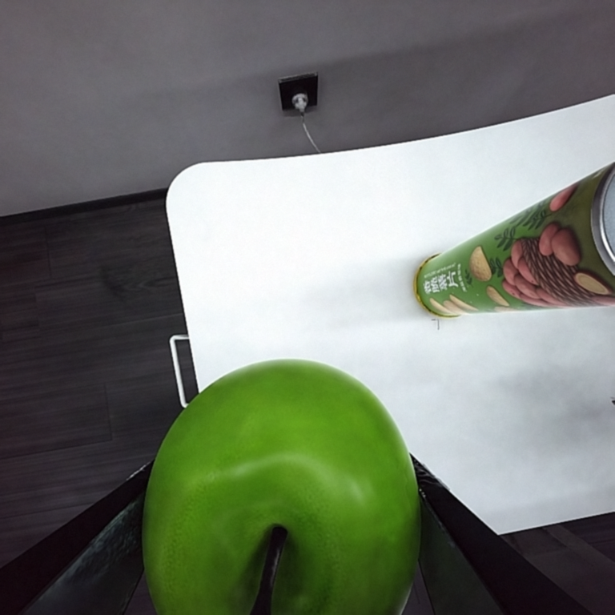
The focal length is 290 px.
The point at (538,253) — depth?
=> The camera is 14.7 centimetres from the point at (538,253).
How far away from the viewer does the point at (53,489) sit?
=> Roughly 96.6 centimetres.
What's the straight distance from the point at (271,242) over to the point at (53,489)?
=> Close to 123.2 centimetres.
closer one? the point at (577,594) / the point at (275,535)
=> Closer: the point at (275,535)
